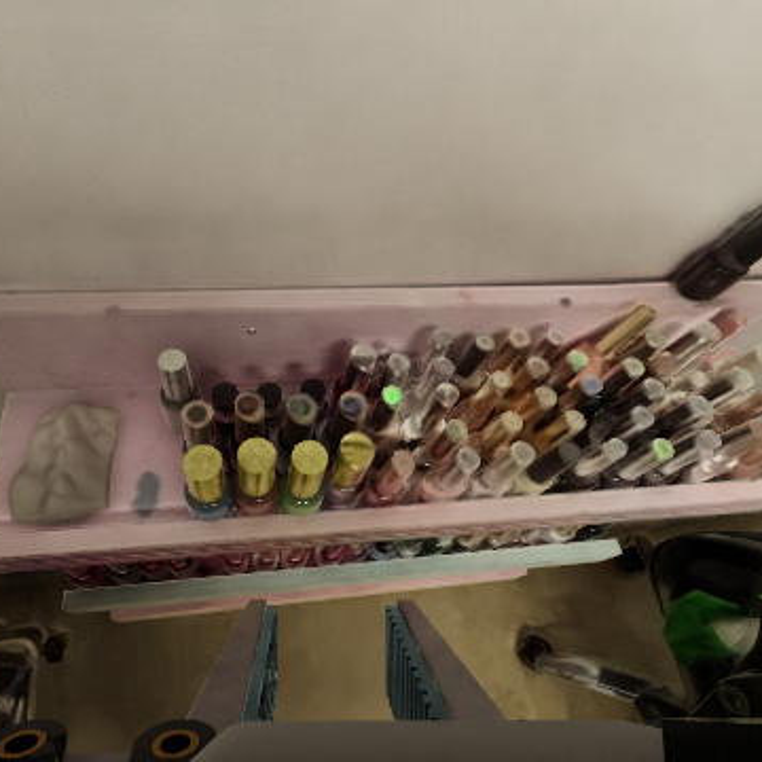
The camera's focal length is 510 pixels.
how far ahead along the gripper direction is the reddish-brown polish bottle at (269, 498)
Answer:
6.7 inches
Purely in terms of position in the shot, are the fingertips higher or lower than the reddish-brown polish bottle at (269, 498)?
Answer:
lower
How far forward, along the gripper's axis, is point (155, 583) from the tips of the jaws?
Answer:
13.9 inches
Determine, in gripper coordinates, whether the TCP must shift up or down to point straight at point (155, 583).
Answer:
down
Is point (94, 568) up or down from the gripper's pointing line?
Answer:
down
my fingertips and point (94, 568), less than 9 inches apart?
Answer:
no
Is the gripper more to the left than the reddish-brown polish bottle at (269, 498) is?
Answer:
no
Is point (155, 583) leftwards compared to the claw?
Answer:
yes
